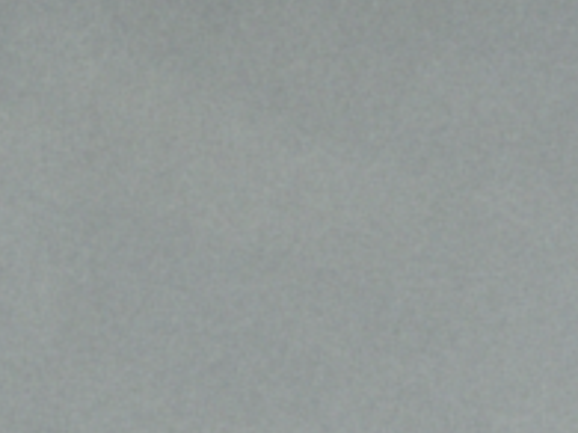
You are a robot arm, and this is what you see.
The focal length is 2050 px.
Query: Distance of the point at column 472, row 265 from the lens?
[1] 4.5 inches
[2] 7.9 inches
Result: 2
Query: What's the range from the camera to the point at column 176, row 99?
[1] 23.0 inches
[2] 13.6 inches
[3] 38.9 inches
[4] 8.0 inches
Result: 4
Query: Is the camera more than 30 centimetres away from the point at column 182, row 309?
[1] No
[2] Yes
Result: 1
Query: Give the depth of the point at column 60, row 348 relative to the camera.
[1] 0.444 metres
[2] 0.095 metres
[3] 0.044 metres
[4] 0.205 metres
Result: 4
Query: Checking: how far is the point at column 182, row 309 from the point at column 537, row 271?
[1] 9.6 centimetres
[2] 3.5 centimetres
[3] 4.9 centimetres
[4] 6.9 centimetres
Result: 2
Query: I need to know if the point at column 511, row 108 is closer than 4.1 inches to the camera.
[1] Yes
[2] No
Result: 2
